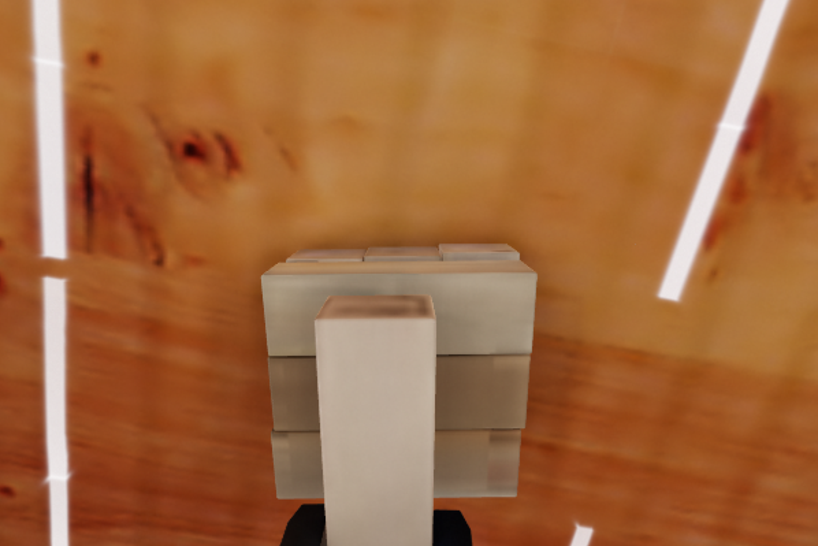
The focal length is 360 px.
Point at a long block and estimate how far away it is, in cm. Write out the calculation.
Pixel: (379, 513)
Edge pixels: (321, 454), (433, 452)
Apparent size = √((433 − 321)² + (454 − 452)²) = 112 px
Physical size ≈ 2.4 cm
Depth = focal length × physical size ÷ apparent size = 360 × 2.4 ÷ 112 = 7.7 cm
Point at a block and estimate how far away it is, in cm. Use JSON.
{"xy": [450, 252], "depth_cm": 11.2}
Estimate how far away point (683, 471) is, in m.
0.14
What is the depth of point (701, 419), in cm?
14.0
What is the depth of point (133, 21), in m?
0.11
